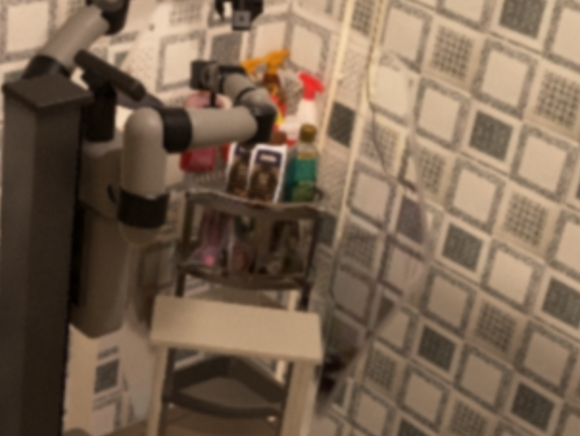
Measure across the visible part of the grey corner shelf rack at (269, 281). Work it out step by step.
True span ≈ 33.7 cm
Opposite edges: (182, 228), (318, 244)
Span in the image = √((318 - 182)² + (244 - 228)²) = 137 px
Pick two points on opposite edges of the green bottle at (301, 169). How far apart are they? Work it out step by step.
True span ≈ 15.2 cm
Opposite edges: (297, 201), (305, 142)
Span in the image = √((305 - 297)² + (201 - 142)²) = 60 px
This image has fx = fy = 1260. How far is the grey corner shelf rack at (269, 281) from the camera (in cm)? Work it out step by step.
Distance = focal length · true span / span in the image = 1260 · 33.7 / 137 = 309.9 cm
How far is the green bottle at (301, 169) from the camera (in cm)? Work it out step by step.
Distance = focal length · true span / span in the image = 1260 · 15.2 / 60 = 319.2 cm
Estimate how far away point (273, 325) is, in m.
2.987
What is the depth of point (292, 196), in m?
3.075
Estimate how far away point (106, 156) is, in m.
2.330
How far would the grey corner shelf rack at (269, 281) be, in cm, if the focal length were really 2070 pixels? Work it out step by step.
Distance = focal length · true span / span in the image = 2070 · 33.7 / 137 = 509.2 cm
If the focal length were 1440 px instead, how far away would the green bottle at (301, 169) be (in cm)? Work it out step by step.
Distance = focal length · true span / span in the image = 1440 · 15.2 / 60 = 364.8 cm
